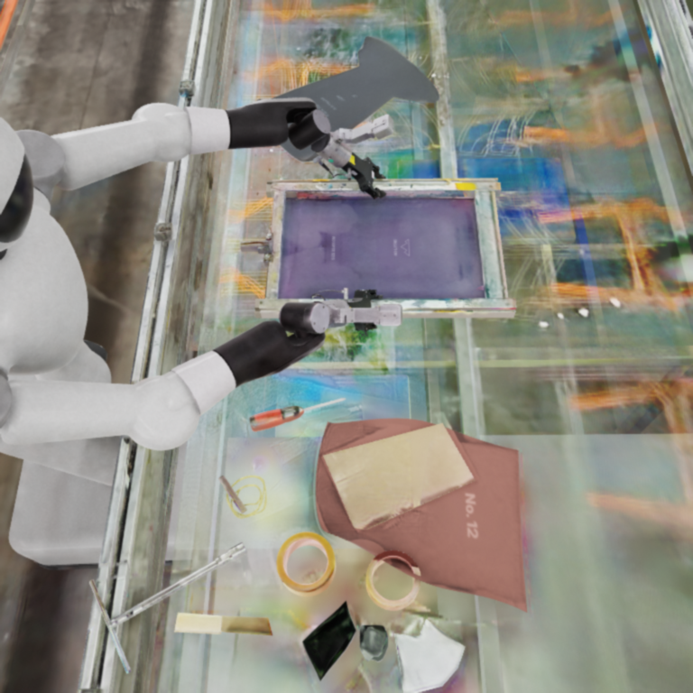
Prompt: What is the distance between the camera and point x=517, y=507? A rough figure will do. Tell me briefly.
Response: The camera depth at point x=517, y=507 is 4 feet.

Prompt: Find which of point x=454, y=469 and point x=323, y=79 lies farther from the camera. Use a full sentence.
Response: Of point x=454, y=469 and point x=323, y=79, the more remote from the camera is point x=323, y=79.

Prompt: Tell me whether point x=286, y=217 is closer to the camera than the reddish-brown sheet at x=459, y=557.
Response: no

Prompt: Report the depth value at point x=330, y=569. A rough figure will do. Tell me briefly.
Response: The z-distance from the camera to point x=330, y=569 is 4 feet.

